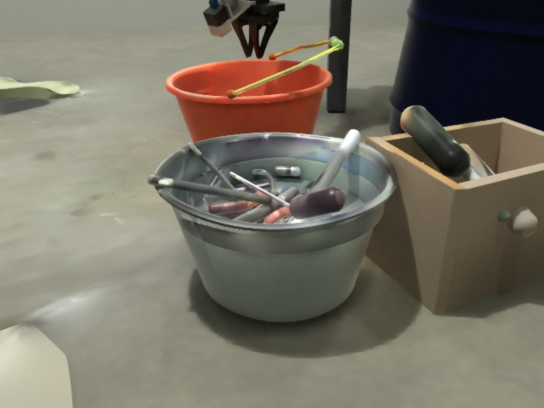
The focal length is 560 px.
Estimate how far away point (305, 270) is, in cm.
64.1
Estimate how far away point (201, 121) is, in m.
0.967
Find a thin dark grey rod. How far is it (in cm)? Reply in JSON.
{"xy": [213, 169], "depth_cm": 77.5}
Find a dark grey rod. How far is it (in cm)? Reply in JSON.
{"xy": [154, 180], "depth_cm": 64.9}
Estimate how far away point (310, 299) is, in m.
0.678
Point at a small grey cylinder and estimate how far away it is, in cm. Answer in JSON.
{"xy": [282, 170], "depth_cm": 82.8}
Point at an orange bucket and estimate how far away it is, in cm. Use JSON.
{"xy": [233, 112], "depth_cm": 93.0}
